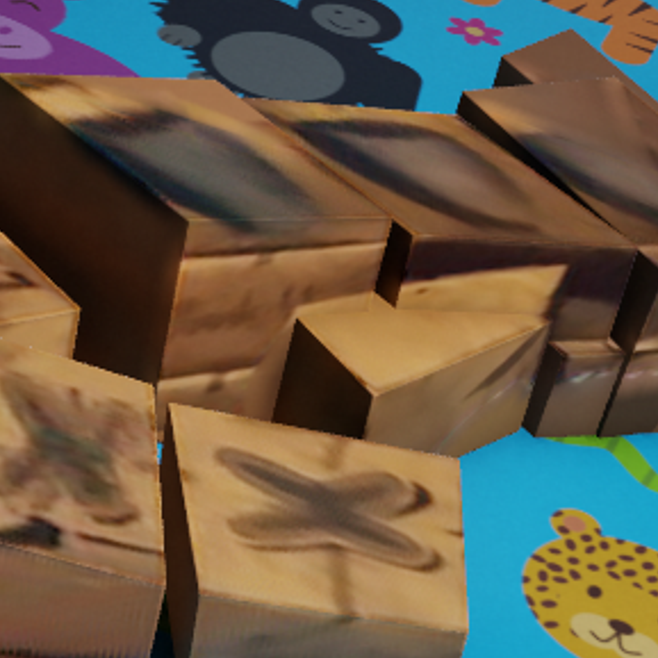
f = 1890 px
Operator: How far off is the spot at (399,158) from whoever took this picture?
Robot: Approximately 731 mm
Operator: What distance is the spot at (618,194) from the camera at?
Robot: Approximately 755 mm
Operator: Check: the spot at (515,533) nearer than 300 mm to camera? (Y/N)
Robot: N
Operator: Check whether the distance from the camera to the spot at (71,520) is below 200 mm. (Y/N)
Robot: N
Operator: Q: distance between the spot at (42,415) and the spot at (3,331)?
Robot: Approximately 61 mm
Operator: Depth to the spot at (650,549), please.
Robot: Approximately 714 mm
